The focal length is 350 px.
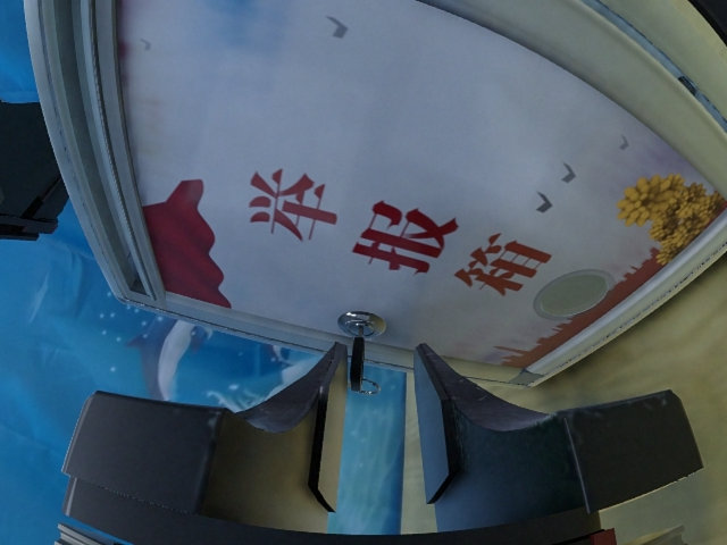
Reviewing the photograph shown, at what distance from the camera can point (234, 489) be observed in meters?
0.033

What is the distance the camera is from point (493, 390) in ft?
0.893

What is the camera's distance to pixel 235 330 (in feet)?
0.591

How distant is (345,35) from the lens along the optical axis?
6.7cm

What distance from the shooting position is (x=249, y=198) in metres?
0.109

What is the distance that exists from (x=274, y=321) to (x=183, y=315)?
54 mm

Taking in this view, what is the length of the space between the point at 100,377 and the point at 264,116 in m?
0.459

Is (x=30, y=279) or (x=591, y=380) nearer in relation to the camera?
(x=591, y=380)

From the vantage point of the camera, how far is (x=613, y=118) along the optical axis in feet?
0.236

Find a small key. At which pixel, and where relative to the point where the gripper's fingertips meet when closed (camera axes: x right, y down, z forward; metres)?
(357, 361), offset (-0.009, 0.009, 0.001)

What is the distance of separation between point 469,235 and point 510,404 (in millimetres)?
58

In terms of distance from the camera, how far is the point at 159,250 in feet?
0.443

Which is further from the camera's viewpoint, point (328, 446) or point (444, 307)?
point (444, 307)

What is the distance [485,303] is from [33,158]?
226 millimetres

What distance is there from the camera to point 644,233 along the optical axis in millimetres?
101

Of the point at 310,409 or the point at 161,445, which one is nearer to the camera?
the point at 161,445

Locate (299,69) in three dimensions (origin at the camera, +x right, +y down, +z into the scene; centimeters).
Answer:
(-1.5, -4.9, 7.4)

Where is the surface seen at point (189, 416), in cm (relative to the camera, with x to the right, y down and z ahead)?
(-1.8, 1.5, 3.2)
